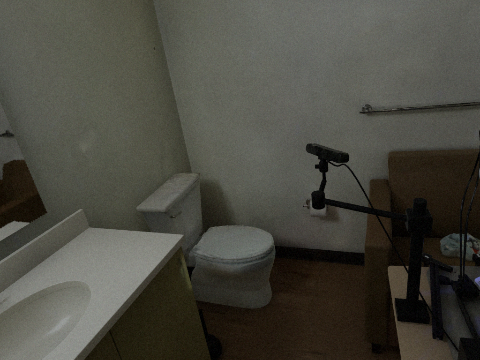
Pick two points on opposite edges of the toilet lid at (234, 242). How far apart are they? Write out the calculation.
True size ≈ 48.0 cm
Edge pixels: (198, 242), (273, 242)
Size in the image = 273 - 198 = 75 px
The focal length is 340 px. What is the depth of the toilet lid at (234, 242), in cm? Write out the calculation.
Distance = focal length · true size / size in the image = 340 · 48.0 / 75 = 217.6 cm
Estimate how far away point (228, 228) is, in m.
2.25
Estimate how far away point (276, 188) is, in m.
2.36
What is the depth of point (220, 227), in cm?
227.8
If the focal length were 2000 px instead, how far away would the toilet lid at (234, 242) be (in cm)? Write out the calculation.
Distance = focal length · true size / size in the image = 2000 · 48.0 / 75 = 1280.0 cm
